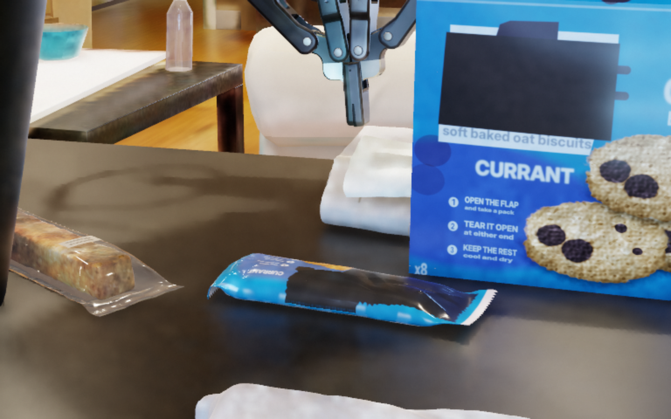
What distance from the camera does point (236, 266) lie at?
667 mm

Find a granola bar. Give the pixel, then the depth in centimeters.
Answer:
(327, 285), 64.4 centimeters

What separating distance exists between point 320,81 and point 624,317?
1.576 metres

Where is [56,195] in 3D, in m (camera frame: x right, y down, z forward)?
(-0.178, -0.009, 0.851)

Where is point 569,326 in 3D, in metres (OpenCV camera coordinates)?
(0.110, 0.055, 0.631)

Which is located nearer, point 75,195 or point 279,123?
point 75,195

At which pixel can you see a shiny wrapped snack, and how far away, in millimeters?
(37,243), 687 millimeters

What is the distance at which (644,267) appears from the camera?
66.3 cm

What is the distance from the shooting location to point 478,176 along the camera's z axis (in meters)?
0.677

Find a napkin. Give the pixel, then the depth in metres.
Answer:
(384, 168), 0.764 metres

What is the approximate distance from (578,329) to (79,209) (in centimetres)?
33.6

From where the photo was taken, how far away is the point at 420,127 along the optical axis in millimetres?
684

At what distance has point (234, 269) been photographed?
664 millimetres

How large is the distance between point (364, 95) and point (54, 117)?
1957 millimetres

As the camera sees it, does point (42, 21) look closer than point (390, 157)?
Yes

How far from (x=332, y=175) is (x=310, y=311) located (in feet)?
0.536

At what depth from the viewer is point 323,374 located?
574mm

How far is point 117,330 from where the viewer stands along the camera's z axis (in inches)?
24.57

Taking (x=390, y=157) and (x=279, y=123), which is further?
(x=279, y=123)

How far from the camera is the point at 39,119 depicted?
264.5 centimetres
